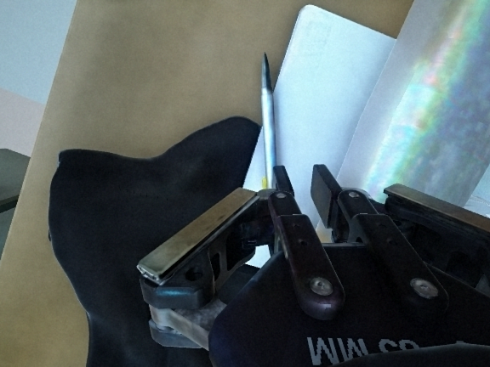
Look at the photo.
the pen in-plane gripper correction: Left: 1.5 cm and up: 1.6 cm.
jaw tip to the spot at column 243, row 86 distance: 9.2 cm.
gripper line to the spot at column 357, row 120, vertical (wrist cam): Up: 2.3 cm.
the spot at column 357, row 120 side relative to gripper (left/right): Right.
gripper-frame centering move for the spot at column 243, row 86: Left: 3.4 cm and up: 4.7 cm.
